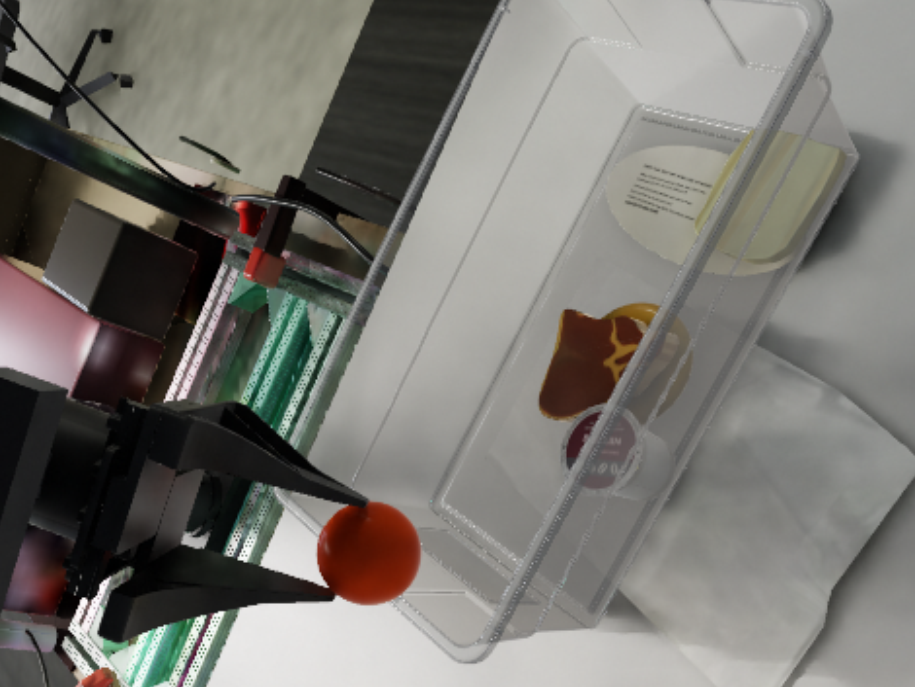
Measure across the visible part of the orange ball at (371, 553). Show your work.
True size ≈ 4.9 cm
Edge pixels: (317, 566), (420, 542)
Size in the image = √((420 − 317)² + (566 − 542)²) = 106 px
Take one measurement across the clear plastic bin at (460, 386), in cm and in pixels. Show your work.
True size ≈ 21.0 cm
Edge pixels: (399, 209), (737, 378)
Size in the image = √((737 − 399)² + (378 − 209)²) = 378 px
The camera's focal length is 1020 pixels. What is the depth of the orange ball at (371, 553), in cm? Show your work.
Distance = focal length × true size ÷ size in the image = 1020 × 4.9 ÷ 106 = 47.2 cm
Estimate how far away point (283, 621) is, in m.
0.764
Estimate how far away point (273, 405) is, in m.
1.003
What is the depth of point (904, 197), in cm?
50.0
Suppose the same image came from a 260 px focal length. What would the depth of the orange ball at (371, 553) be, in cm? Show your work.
Distance = focal length × true size ÷ size in the image = 260 × 4.9 ÷ 106 = 12.0 cm
